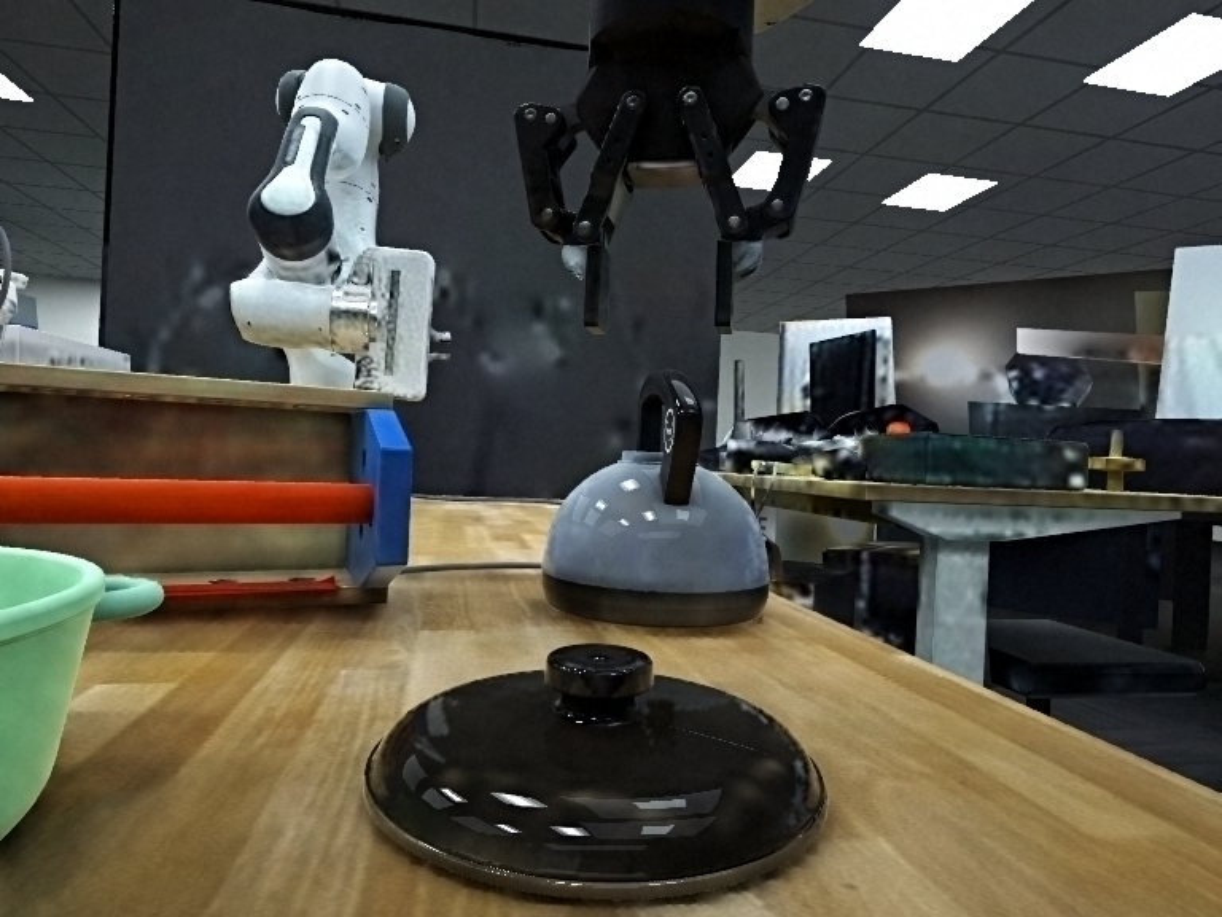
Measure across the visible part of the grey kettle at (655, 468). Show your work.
Actual size ~ 14.9 cm
Opposite edges: (655, 371), (655, 626)
Apparent size = 626 - 371 = 255 px
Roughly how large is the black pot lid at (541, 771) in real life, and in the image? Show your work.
Actual size ~ 11.4 cm
Opposite edges: (364, 771), (819, 771)
Apparent size = 819 - 364 = 455 px
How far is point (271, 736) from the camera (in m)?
0.225
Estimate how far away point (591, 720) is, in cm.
19.7
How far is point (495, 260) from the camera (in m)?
2.168
